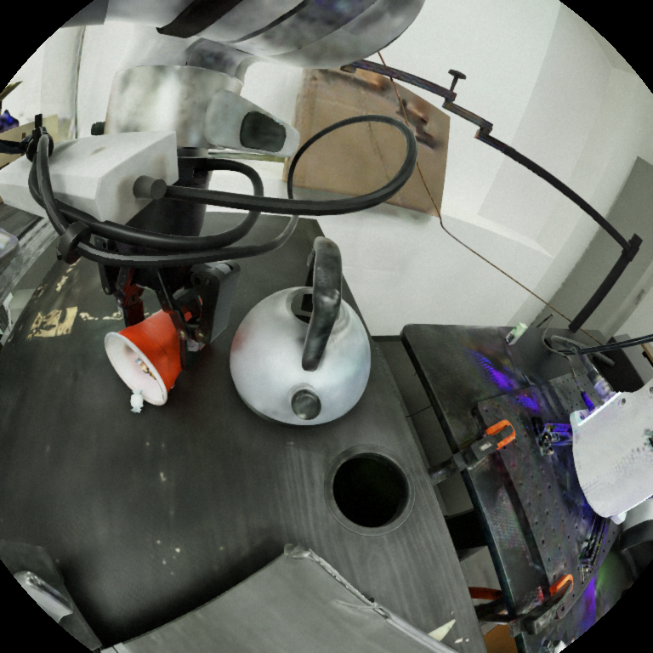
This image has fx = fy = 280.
Q: Which sits in front relative to the camera, the orange handled clamp at x=474, y=592 or the surface at x=287, y=536? Use a full sentence.
A: Measured from the camera, the closer of the orange handled clamp at x=474, y=592 and the surface at x=287, y=536 is the surface at x=287, y=536.
Q: Camera distance of the surface at x=426, y=396? A rough figure will do. Use a full sentence.
A: In camera coordinates, the surface at x=426, y=396 has a depth of 127 centimetres.
Q: Estimate the distance that separates the orange handled clamp at x=474, y=592 and the grey kettle at x=307, y=361. A rough figure will do. Use a full sentence.
A: The 3D distance between the orange handled clamp at x=474, y=592 and the grey kettle at x=307, y=361 comes to 41 centimetres.
Q: Given 30 centimetres, is the red plastic cup at x=156, y=351 nearer the camera than that?
A: Yes.
